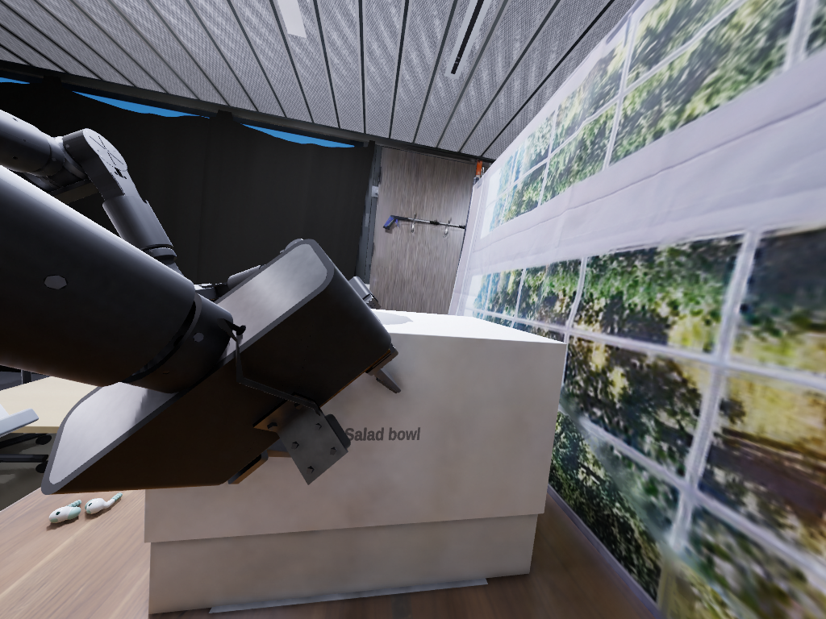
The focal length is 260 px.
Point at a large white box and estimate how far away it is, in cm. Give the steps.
Position in the image: (333, 557)
Edge pixels: (149, 580), (532, 551)
Apparent span = √((532 − 149)² + (580 − 551)²) = 384 px
True span ≈ 38.1 cm
Distance = focal length × true span ÷ apparent span = 260 × 38.1 ÷ 384 = 25.8 cm
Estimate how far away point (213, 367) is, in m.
0.110
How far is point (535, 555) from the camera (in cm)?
33.0
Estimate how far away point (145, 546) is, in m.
0.293
